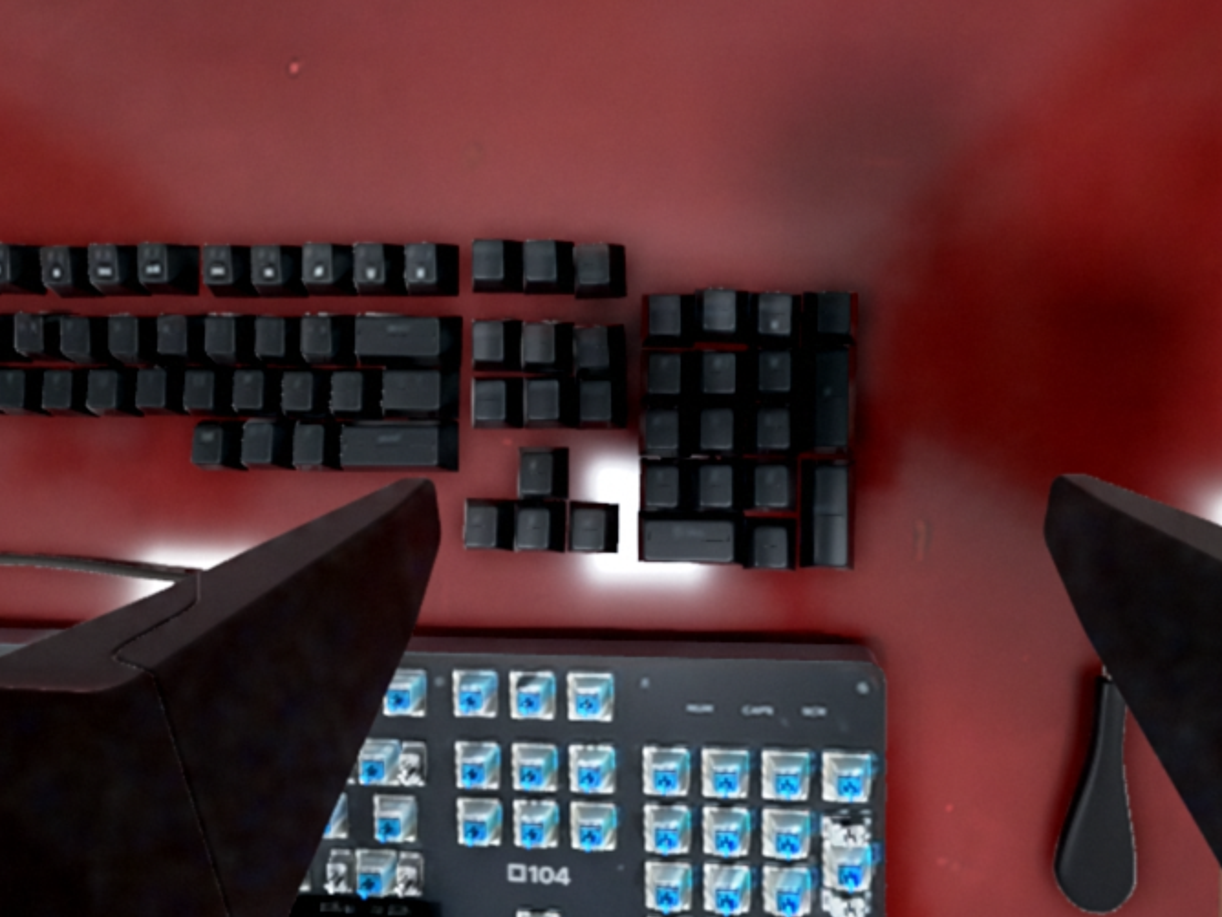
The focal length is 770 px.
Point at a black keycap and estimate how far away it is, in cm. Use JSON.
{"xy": [655, 432], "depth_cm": 25.7}
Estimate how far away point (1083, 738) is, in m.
0.254
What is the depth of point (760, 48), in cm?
26.3
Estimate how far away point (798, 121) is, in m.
0.262
